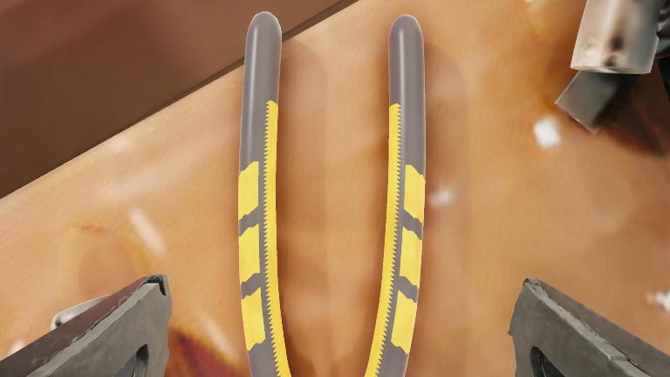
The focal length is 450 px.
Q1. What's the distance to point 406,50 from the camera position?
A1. 5.9 inches

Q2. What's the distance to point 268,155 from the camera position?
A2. 5.8 inches

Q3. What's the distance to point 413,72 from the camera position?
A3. 5.8 inches

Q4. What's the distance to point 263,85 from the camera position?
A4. 5.8 inches

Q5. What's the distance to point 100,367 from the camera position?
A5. 2.7 inches

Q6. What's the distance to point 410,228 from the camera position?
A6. 5.6 inches

